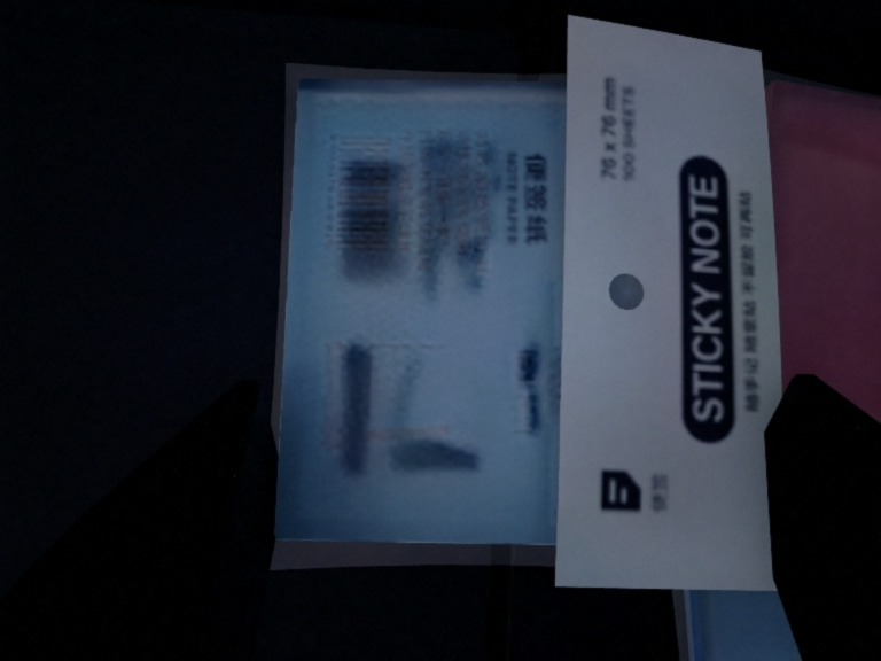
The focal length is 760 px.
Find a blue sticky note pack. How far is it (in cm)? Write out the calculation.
Pixel: (527, 417)
Endpoints: (278, 294), (778, 306)
Size in the image = √((778 − 278)² + (306 − 294)²) = 500 px
Physical size ≈ 8.0 cm
Depth = focal length × physical size / size in the image = 760 × 8.0 / 500 = 12.2 cm
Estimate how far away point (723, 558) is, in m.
0.12
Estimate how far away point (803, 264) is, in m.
0.20
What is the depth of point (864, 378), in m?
0.19
